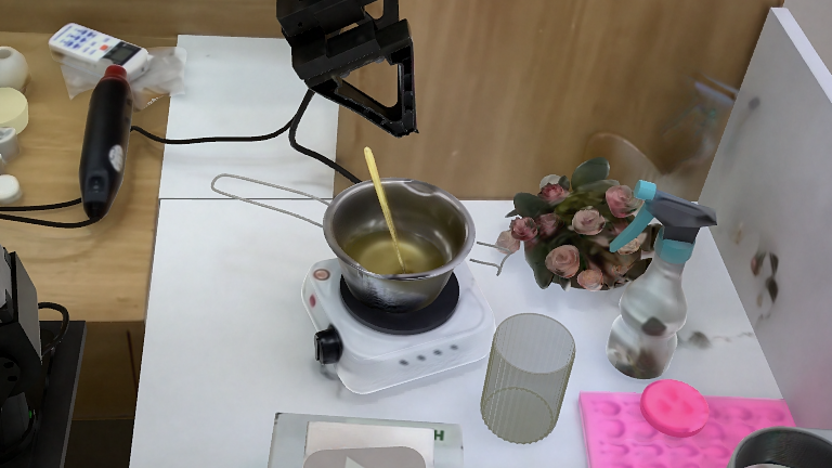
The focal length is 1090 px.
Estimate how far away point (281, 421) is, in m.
0.769
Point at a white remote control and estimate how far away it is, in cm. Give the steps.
Position in the image: (77, 52)
Edges: (50, 37), (142, 70)
Apparent size = sqrt((142 - 50)^2 + (70 - 37)^2) = 98 px
Real size: about 10.8 cm
Distance = focal length * real size / apparent size = 1090 * 10.8 / 98 = 120.1 cm
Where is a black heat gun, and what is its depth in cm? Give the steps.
Position in the image: (112, 107)
Edges: (83, 138), (127, 145)
Apparent size = sqrt((127 - 83)^2 + (145 - 138)^2) = 45 px
Real size: about 4.1 cm
Distance = focal length * real size / apparent size = 1090 * 4.1 / 45 = 99.3 cm
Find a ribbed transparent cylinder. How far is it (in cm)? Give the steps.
Position in the image: (523, 341)
Edges: (514, 442), (540, 314)
Apparent size = sqrt((540 - 514)^2 + (442 - 314)^2) = 131 px
Real size: about 10.3 cm
Distance = focal length * real size / apparent size = 1090 * 10.3 / 131 = 85.7 cm
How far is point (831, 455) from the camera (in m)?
0.632
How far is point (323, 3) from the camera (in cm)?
57.2
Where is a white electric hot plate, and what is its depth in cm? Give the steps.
Position in the image: (426, 349)
Edges: (316, 333), (484, 295)
Apparent size = sqrt((484 - 316)^2 + (333 - 295)^2) = 172 px
Real size: about 14.5 cm
Distance = focal length * real size / apparent size = 1090 * 14.5 / 172 = 91.9 cm
